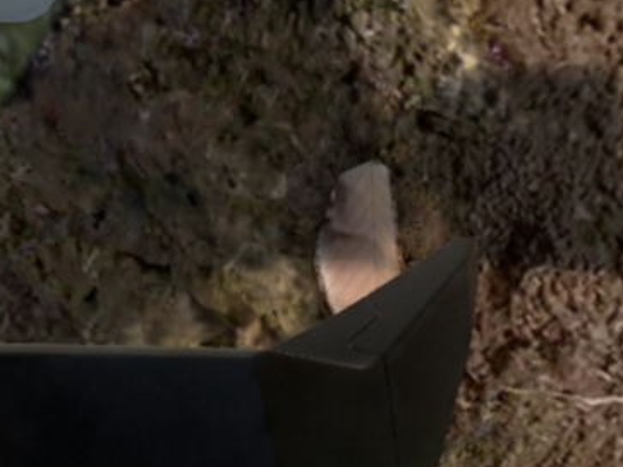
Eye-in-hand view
[INFO] the point at (67, 292) or the point at (407, 387) farther away: point at (67, 292)
[INFO] farther from lens, the point at (26, 421) or the point at (445, 127): point at (445, 127)
[INFO] depth reading for the point at (48, 246) (centimeters): 21.1
[INFO] camera depth of the point at (589, 230) (centimeters): 14.1
[INFO] range to the point at (98, 376) (centimeters): 4.9
[INFO] distance from the point at (98, 376) to the point at (48, 246) (centimeters): 17.3
[INFO] the point at (407, 387) / the point at (67, 292) distance (centimeters): 16.5
